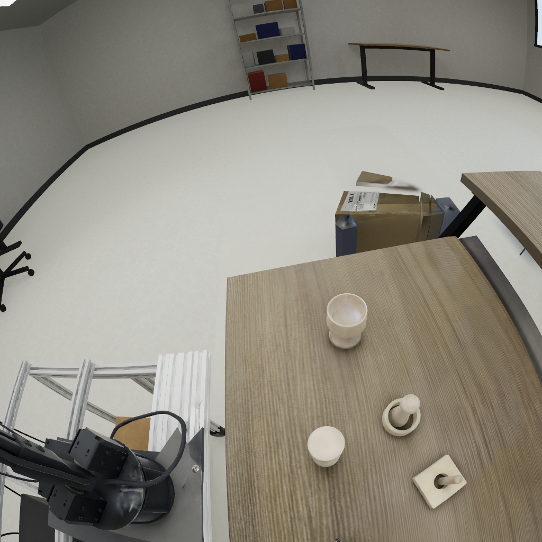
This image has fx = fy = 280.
**Question:** How far back from the lens is the wooden egg cup at x=349, y=329? In inches, please. Tell me briefly.
**Answer:** 11.6 inches, roughly.

**Question:** camera to the wooden ring at x=392, y=404 distance pls
In inches, please. Tell me briefly.
**Answer:** 10.2 inches.

**Question:** Point x=263, y=436 vs the wooden cylinder at x=327, y=449: is the first one nearer the camera? True or false?
**Answer:** False

**Question:** From this vantage point, how far off is the square wooden block at x=430, y=492? In inches, please. Answer in a sentence.
**Answer:** It's about 7.3 inches away.

**Question:** Kindly provide the distance between the square wooden block at x=430, y=492 and the wooden cylinder at x=327, y=449. In inches, please. Answer in a sentence.
**Answer:** It's about 5.6 inches.

**Question:** distance camera point x=47, y=488
In inches, please. Answer in a sentence.
**Answer:** It's 7.8 inches away.

